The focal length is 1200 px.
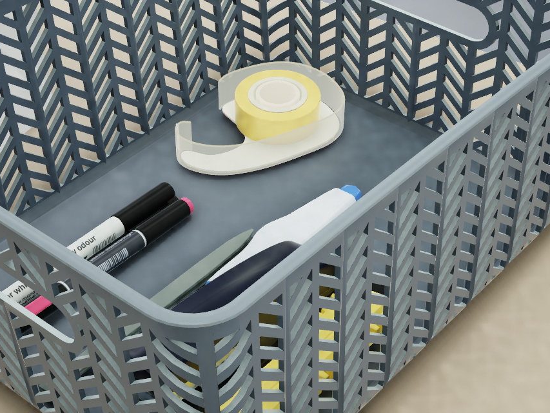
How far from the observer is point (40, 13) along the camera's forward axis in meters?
0.58

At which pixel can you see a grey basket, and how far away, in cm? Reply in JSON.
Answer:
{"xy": [409, 236], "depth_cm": 48.1}

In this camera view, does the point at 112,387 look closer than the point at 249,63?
Yes

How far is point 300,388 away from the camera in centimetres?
46.1

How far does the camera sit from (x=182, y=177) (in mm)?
651

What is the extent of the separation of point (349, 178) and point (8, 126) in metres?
0.18

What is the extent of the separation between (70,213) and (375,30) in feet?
0.64

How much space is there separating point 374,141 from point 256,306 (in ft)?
0.94

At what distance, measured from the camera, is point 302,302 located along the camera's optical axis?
0.43 metres

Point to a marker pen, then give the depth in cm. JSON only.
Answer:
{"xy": [114, 255], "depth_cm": 58.6}

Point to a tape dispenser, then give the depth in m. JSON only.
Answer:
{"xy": [273, 111], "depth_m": 0.657}

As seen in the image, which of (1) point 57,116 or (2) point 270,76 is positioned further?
(2) point 270,76

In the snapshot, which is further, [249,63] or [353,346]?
[249,63]

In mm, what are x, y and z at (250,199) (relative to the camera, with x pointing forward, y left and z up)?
(636, 13, 4)

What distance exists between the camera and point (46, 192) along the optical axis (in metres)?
0.63

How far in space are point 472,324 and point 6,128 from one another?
24.5 cm

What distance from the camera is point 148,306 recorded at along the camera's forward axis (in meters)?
0.39

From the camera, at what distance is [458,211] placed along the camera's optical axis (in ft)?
1.68

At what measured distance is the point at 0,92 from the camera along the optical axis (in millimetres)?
580

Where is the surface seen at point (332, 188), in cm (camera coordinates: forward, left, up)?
(64.4, -3.1, 1.0)
